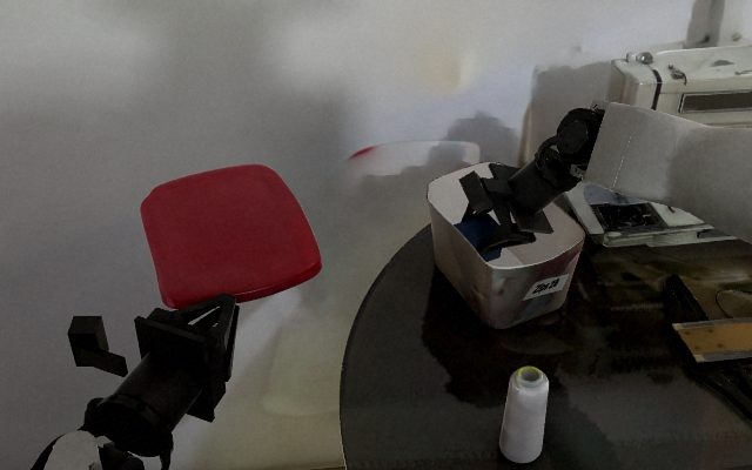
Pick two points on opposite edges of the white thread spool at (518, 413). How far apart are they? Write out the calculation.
Physical span ≈ 4.1 cm
Endpoints: (504, 412), (545, 416)
Span in pixels = √((545 − 504)² + (416 − 412)²) = 41 px
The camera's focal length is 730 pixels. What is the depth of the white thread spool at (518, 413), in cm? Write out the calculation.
Distance from the camera = focal length × physical span ÷ span in pixels = 730 × 4.1 ÷ 41 = 73.0 cm
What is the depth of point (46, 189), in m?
1.19
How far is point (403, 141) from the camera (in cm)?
120.4
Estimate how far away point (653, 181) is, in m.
0.73
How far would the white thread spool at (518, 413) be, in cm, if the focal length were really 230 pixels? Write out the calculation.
Distance from the camera = focal length × physical span ÷ span in pixels = 230 × 4.1 ÷ 41 = 23.0 cm
